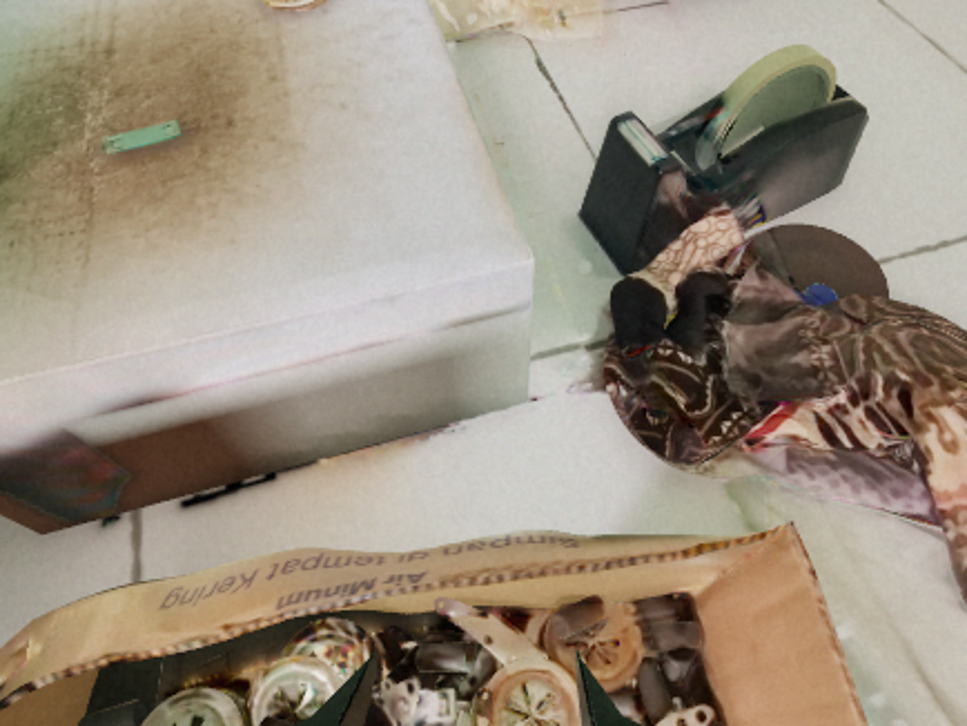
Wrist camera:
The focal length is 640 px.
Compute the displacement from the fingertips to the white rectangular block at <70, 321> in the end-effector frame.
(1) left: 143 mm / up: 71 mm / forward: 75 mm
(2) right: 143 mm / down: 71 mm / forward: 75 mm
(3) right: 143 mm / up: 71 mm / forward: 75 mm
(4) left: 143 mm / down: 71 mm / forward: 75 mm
(1) left: 143 mm / up: 71 mm / forward: 75 mm
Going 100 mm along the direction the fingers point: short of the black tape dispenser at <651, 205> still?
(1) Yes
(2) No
(1) Yes
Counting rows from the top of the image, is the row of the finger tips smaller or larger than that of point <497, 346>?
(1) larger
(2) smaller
(1) larger
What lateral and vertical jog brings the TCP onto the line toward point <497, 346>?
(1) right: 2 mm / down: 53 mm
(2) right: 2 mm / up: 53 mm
(2) right: 2 mm / up: 53 mm
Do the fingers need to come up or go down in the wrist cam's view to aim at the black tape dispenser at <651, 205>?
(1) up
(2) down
(1) up
